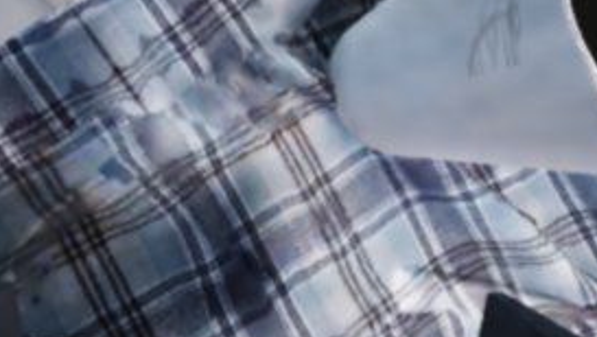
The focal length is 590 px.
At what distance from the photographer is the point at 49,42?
240 mm

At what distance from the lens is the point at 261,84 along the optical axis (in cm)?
27.2

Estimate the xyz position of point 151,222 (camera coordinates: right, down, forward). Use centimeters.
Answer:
(-6.5, 2.3, 25.7)

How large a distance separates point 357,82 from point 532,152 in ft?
0.29

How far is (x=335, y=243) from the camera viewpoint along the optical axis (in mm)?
284

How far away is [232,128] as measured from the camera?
26.8 centimetres

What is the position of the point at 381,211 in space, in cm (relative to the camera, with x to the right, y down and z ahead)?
(3.8, 1.9, 29.0)

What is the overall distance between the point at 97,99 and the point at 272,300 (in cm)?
11.8

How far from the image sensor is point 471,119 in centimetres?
17.0

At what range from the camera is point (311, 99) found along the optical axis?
0.28 metres

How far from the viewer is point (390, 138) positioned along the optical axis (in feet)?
0.79

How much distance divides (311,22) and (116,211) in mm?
127

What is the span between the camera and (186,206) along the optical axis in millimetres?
264

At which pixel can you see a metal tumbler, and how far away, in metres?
(560, 31), 0.120 metres

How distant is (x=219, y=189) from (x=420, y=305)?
110 mm
